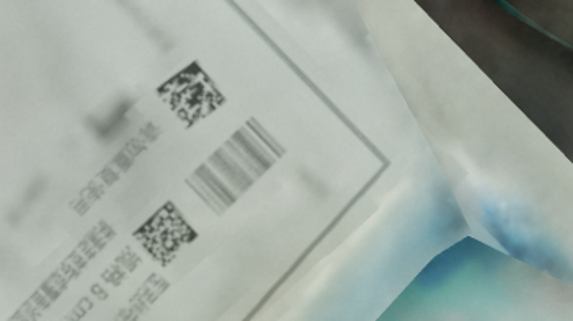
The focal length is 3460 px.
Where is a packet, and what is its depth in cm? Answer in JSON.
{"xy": [521, 202], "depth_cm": 50.7}
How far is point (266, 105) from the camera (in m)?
0.511
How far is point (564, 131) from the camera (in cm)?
54.1
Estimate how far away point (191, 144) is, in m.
0.510
